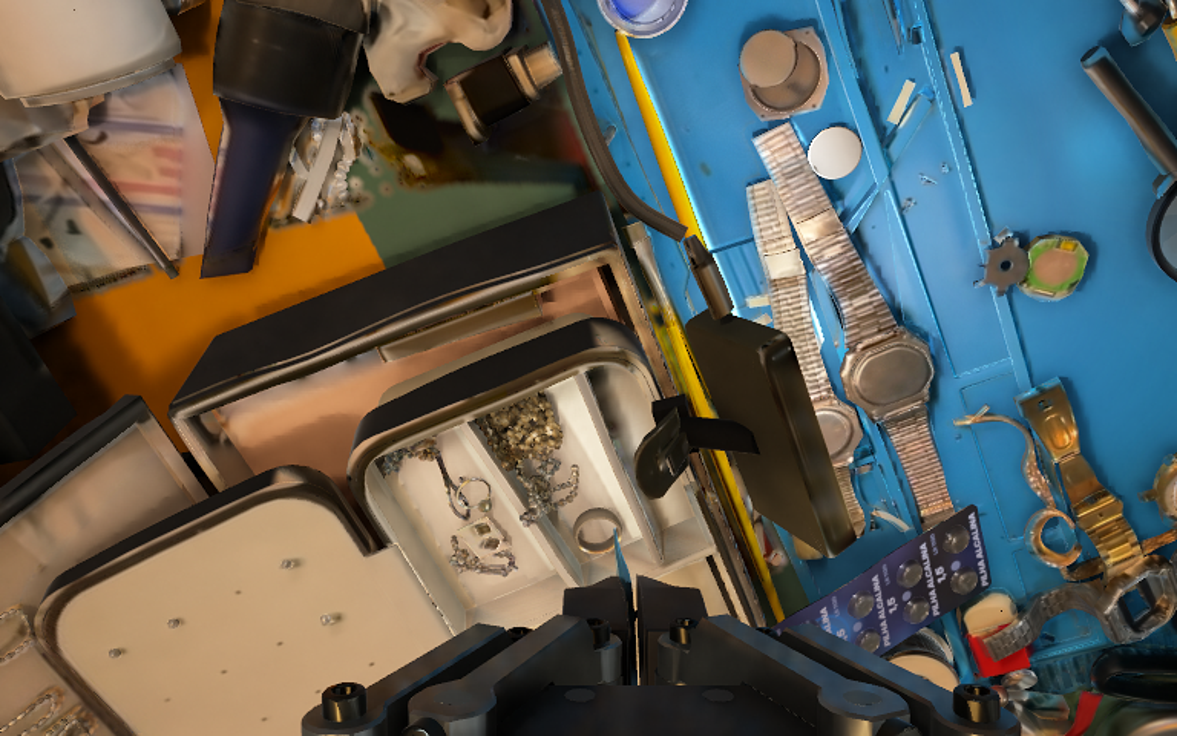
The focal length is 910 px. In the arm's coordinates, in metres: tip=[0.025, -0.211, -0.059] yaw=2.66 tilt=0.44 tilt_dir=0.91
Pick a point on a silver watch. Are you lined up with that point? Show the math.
Silver watch: at (1163, 580)
Going straight down, the gripper lands at: (624, 572)
Offset right in the picture ≈ 0.236 m
Offset up in the picture ≈ -0.119 m
Picture right, in the arm's axes = (cos(yaw), sin(yaw)) = (cos(2.66), sin(2.66)) = (-0.886, 0.463)
Picture up, in the arm's axes = (-sin(yaw), cos(yaw)) = (-0.463, -0.886)
Move = offset right × picture right + offset up × picture up = 0.236 × (-0.886, 0.463) + (-0.119) × (-0.463, -0.886) = (-0.154, 0.215) m
Target = tip + move = (0.025, -0.211) + (-0.154, 0.215) = (-0.129, 0.004) m
Length of the move = √((-0.154)² + 0.215²) = 0.264 m
Lined up (within 0.02 m)? 0.264 ≥ 0.02, so no
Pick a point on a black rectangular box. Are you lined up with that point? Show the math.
Black rectangular box: at (742, 394)
Going straight down, the gripper lands at: (624, 572)
Offset right in the picture ≈ 0.031 m
Offset up in the picture ≈ 0.027 m
Picture right, in the arm's axes = (cos(yaw), sin(yaw)) = (cos(2.66), sin(2.66)) = (-0.886, 0.463)
Picture up, in the arm's axes = (-sin(yaw), cos(yaw)) = (-0.463, -0.886)
Move = offset right × picture right + offset up × picture up = 0.031 × (-0.886, 0.463) + 0.027 × (-0.463, -0.886) = (-0.040, -0.010) m
Target = tip + move = (0.025, -0.211) + (-0.040, -0.010) = (-0.015, -0.221) m
Length of the move = √((-0.040)² + (-0.010)²) = 0.041 m
Lined up (within 0.02 m)? 0.041 ≥ 0.02, so no
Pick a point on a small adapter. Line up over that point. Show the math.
Small adapter: at (527, 77)
Going straight down, the gripper lands at: (624, 572)
Offset right in the picture ≈ -0.044 m
Offset up in the picture ≈ 0.094 m
Picture right, in the arm's axes = (cos(yaw), sin(yaw)) = (cos(2.66), sin(2.66)) = (-0.886, 0.463)
Picture up, in the arm's axes = (-sin(yaw), cos(yaw)) = (-0.463, -0.886)
Move = offset right × picture right + offset up × picture up = -0.044 × (-0.886, 0.463) + 0.094 × (-0.463, -0.886) = (-0.005, -0.104) m
Target = tip + move = (0.025, -0.211) + (-0.005, -0.104) = (0.020, -0.315) m
Length of the move = √((-0.005)² + (-0.104)²) = 0.104 m
Lined up already (within 0.02 m)? 0.104 ≥ 0.02, so no
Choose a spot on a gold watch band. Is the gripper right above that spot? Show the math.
Gold watch band: at (1056, 428)
Going straight down, the gripper lands at: (624, 572)
Offset right in the picture ≈ 0.174 m
Offset up in the picture ≈ -0.047 m, after correcting for the viewing angle (in raw pixels, the point is above the landing spot)
Picture right, in the arm's axes = (cos(yaw), sin(yaw)) = (cos(2.66), sin(2.66)) = (-0.886, 0.463)
Picture up, in the arm's axes = (-sin(yaw), cos(yaw)) = (-0.463, -0.886)
Move = offset right × picture right + offset up × picture up = 0.174 × (-0.886, 0.463) + (-0.047) × (-0.463, -0.886) = (-0.132, 0.122) m
Target = tip + move = (0.025, -0.211) + (-0.132, 0.122) = (-0.107, -0.089) m
Length of the move = √((-0.132)² + 0.122²) = 0.180 m
Lined up (within 0.02 m)? 0.180 ≥ 0.02, so no
